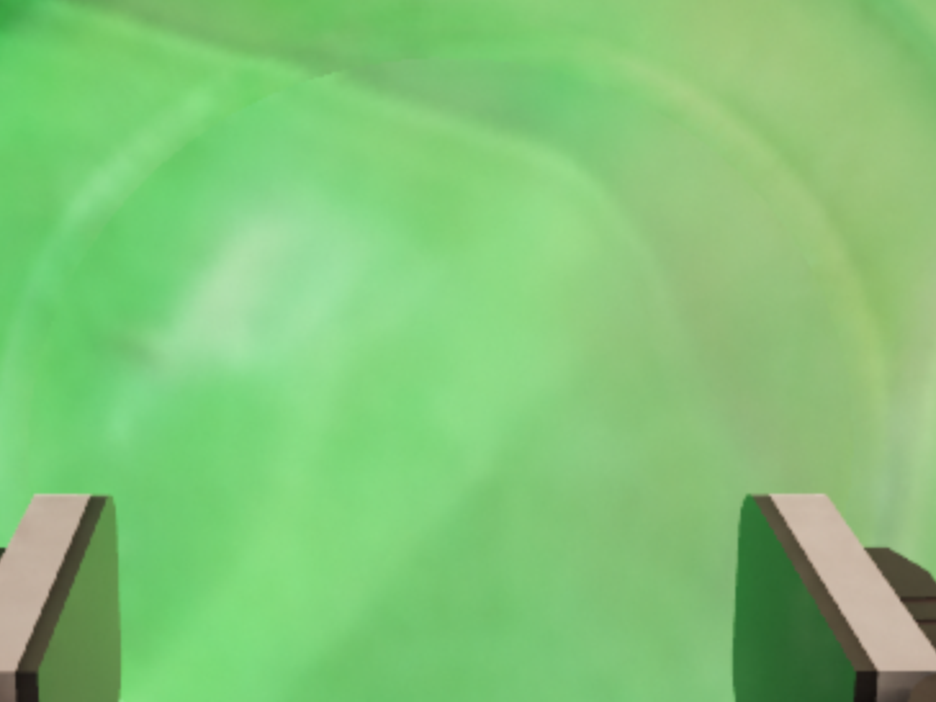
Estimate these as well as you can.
- sideways move needed to align with the surface at (587, 78)? In centimeters, please.
- 2.3 centimetres right, more or less.
- Along the gripper's pointing direction, would the surface at (587, 78) lie beyond a 4.1 centimetres advance? Answer yes or no.
- Yes
- What's the approach distance from the fingertips to the surface at (682, 410)? In centimeters, please.
- It's 8.3 centimetres.
- How far is the surface at (682, 410) laterally from where the fingertips are? In centimeters, please.
- Around 3.8 centimetres right.
